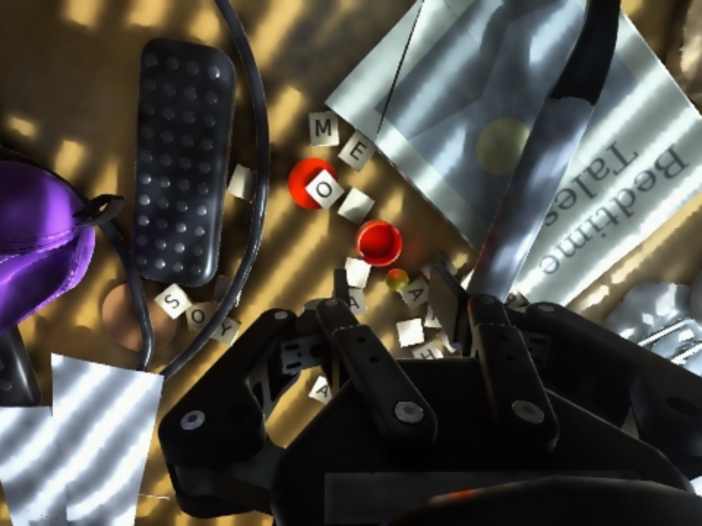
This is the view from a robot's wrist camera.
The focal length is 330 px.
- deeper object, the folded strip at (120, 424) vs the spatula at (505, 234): The folded strip.
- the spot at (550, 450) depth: 7.0 cm.
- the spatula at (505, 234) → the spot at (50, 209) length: 25.3 cm.
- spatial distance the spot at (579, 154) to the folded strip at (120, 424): 36.5 cm.
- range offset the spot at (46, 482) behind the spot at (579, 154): 4.2 cm.
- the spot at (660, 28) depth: 21.6 cm.
